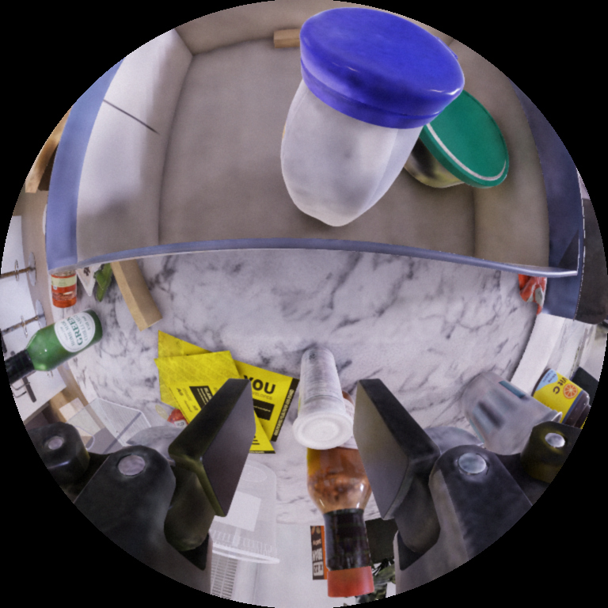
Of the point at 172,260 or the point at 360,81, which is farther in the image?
the point at 172,260

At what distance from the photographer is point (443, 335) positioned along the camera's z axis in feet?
0.58

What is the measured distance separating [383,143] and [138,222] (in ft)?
0.59

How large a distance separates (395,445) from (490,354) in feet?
0.88

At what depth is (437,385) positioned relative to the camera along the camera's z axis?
19.3 cm

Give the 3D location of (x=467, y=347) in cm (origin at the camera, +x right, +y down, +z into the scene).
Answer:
(18.2, 4.9, 18.1)

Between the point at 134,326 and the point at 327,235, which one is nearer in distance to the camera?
the point at 327,235

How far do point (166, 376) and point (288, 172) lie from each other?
233 millimetres

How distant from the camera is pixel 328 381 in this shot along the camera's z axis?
0.13 metres

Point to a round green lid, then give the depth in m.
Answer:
[478,150], 0.079 m

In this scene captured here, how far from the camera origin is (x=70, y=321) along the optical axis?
135 mm

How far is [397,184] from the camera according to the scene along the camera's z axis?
0.14 metres

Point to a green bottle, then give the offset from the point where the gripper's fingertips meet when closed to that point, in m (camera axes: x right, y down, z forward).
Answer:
(79, 328), offset (-0.264, -0.005, 0.082)

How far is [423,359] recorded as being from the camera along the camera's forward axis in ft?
0.60

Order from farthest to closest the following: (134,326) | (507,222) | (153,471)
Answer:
(134,326), (507,222), (153,471)

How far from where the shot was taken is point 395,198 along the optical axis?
0.14 meters

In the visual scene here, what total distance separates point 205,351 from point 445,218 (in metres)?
0.26

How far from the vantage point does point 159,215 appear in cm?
15.0

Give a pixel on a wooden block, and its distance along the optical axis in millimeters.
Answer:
(146, 311), 158 millimeters

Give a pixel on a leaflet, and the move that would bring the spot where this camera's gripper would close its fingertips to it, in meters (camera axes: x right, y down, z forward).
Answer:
[267, 395], offset (-0.036, 0.058, 0.132)

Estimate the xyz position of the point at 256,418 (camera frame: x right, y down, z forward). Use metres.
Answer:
(-0.051, 0.122, 0.198)
